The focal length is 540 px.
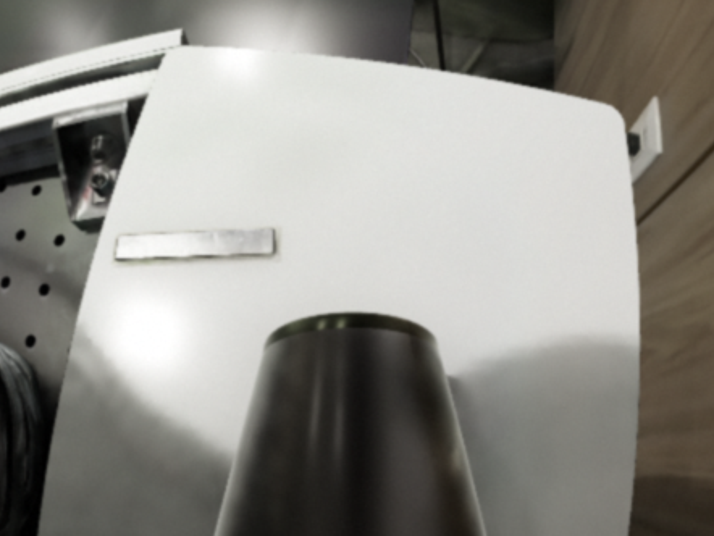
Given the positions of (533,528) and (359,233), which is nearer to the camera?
(533,528)

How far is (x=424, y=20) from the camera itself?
48.55 inches

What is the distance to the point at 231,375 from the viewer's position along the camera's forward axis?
0.17 meters

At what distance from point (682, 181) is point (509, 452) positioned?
1.458 feet

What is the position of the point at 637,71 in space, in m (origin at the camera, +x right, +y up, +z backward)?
(0.378, 0.265, -0.631)

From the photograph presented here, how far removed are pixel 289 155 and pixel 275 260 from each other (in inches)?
1.64

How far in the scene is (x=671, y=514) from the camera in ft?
1.20

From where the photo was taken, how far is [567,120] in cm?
20.7

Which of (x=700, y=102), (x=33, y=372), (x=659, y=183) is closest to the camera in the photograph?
(x=33, y=372)

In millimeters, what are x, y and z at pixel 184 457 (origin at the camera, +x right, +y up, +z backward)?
(-55, -60, -159)

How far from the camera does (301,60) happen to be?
21.2 centimetres

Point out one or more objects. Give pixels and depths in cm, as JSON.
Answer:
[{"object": "dark cup", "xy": [298, 496], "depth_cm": 10.1}]

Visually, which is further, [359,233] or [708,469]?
[708,469]

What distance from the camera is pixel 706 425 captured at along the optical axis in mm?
352

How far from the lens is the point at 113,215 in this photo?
186mm

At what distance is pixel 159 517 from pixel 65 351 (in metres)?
0.10

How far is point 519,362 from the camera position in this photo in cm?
17.3

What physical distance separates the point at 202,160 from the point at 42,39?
0.21 m
